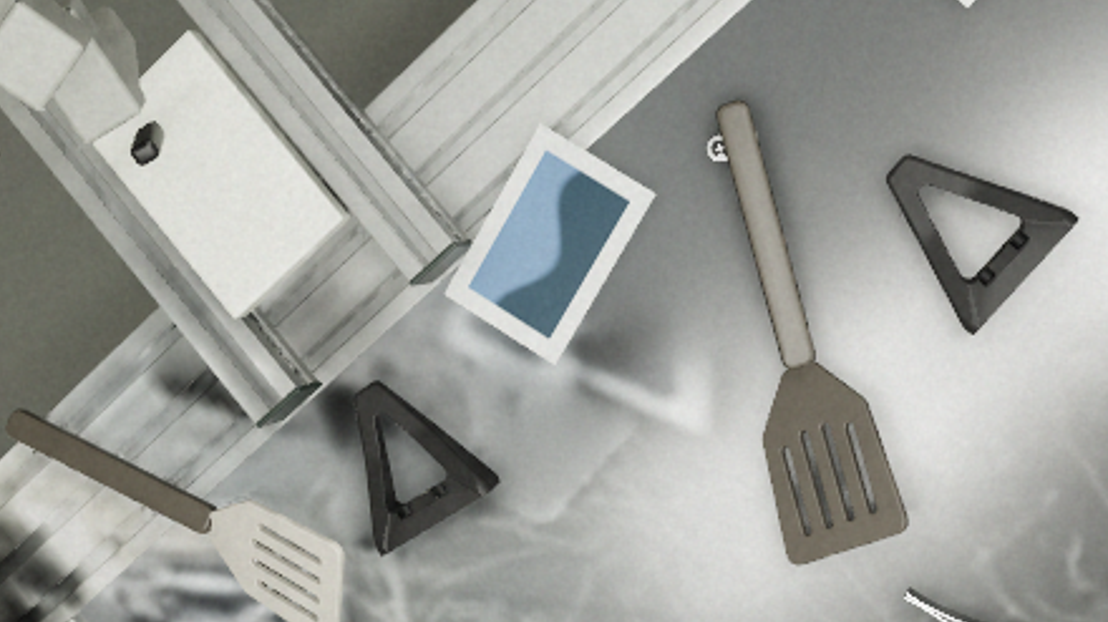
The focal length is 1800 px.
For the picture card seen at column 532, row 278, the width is 6.5 cm.
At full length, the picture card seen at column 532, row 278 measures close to 9.4 cm.
